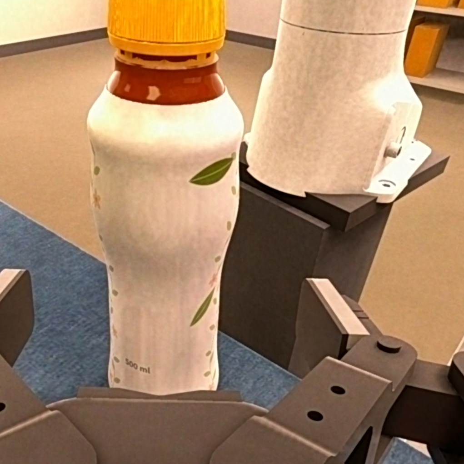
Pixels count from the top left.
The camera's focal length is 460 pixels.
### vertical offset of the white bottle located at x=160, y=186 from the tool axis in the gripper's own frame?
Jog 1.2 inches up.

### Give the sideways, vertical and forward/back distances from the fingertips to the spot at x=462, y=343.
Shift 11.7 inches right, 7.2 inches down and 10.6 inches forward.

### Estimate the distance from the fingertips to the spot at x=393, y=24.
Roughly 13.6 inches.

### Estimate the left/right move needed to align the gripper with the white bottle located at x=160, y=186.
For the white bottle located at x=160, y=186: 0.1 inches left.

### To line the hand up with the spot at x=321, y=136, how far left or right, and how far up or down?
About 5.3 inches right and 0.8 inches up.

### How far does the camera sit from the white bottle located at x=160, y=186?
6.3 inches from the camera.

